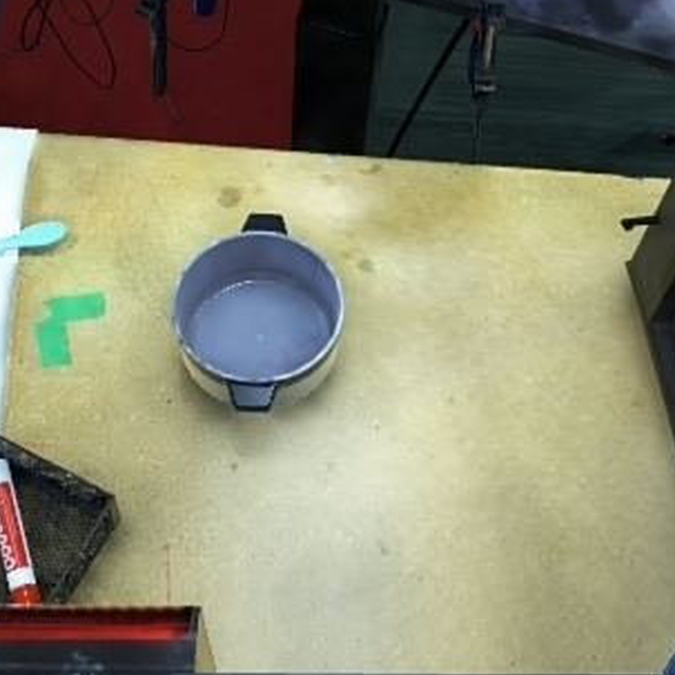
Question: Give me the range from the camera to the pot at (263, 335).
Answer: 91.4 cm

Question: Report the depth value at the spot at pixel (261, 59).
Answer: 195.3 cm

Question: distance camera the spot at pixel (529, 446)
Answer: 88.5 cm

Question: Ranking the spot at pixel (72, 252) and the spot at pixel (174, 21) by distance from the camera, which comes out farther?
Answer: The spot at pixel (174, 21)

